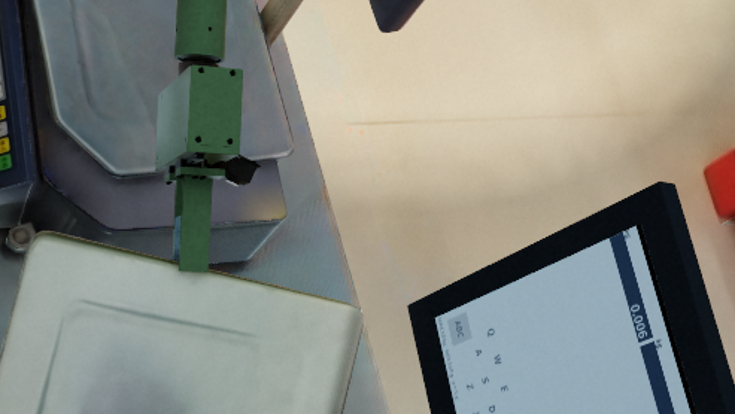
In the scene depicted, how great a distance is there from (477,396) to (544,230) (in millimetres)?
1698

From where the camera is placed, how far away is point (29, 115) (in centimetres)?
123.6

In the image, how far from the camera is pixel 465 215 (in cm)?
254.5

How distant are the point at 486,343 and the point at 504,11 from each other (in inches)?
77.79

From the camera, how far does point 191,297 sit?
1029 millimetres

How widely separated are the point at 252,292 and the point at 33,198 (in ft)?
1.041

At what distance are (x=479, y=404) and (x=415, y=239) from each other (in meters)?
1.530

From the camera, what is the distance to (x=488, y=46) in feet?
9.054

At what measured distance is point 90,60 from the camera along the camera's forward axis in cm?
125.5

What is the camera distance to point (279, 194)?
1300mm

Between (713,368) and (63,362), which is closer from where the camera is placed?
(713,368)

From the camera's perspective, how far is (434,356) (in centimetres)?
98.1

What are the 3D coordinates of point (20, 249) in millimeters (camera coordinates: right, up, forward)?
(-356, -43, 1262)

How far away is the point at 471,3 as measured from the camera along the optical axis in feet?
9.162

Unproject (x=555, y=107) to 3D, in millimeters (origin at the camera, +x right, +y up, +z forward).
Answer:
(427, 226, 2768)

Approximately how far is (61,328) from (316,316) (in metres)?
0.215

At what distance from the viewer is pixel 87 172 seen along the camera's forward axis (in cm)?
122.0

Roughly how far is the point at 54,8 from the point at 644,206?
68.8cm

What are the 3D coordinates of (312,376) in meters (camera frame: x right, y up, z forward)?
(-0.048, -0.146, 1.067)
